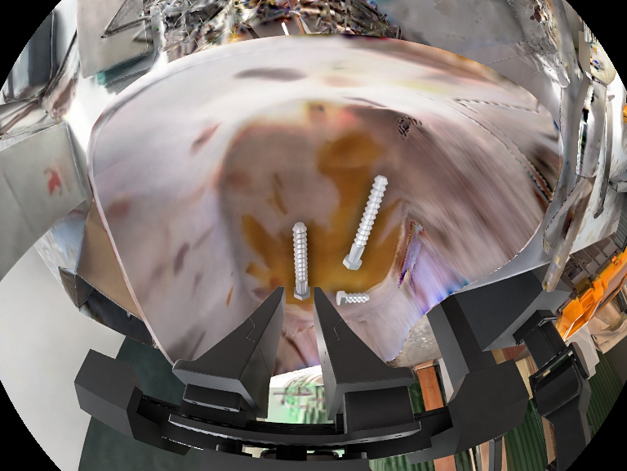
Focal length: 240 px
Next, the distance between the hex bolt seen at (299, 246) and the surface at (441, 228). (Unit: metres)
0.077 m

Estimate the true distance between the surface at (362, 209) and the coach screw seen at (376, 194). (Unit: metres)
0.016 m

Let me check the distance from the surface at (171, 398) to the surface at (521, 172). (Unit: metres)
0.692 m

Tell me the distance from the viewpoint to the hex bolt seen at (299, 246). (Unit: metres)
0.133 m

